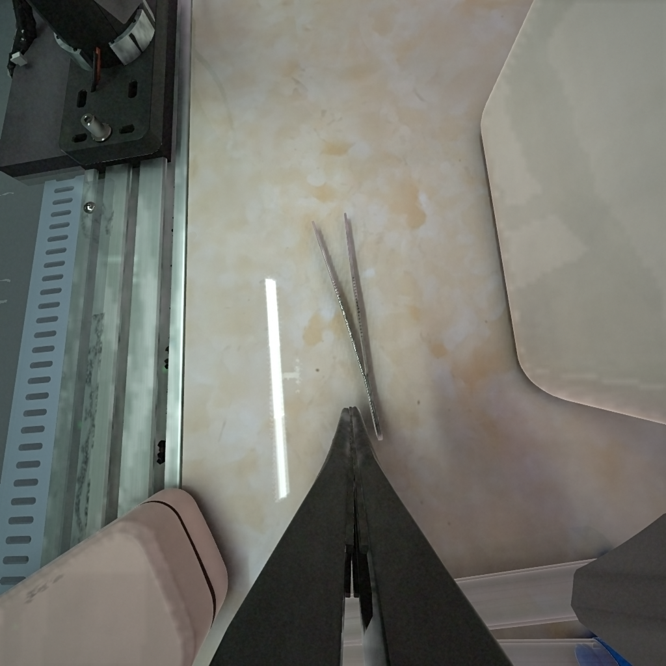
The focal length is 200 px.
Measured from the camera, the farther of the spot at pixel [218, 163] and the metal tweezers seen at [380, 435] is the spot at pixel [218, 163].
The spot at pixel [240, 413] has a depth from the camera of 12.3 cm.
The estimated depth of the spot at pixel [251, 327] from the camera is 13.0 cm.
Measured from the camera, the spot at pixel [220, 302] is 13.4 cm away.
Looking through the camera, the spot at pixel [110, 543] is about 8.7 cm away.
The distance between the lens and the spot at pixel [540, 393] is 11.0 cm.
